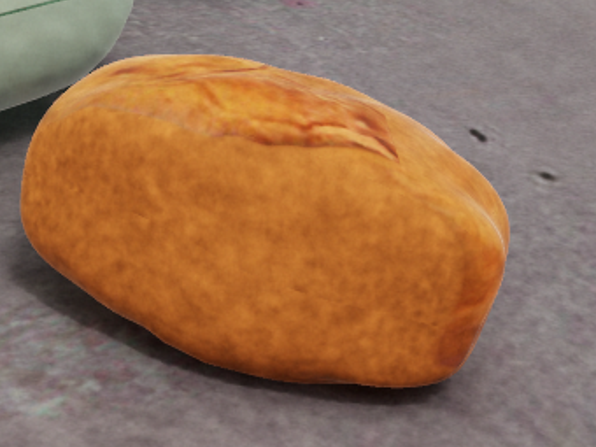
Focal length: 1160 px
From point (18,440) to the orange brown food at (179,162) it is 5 centimeters.
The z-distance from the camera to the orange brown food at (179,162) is 20 centimeters.
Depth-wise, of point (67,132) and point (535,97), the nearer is point (67,132).
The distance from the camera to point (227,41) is 37 centimeters.
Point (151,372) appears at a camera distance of 21 centimeters.
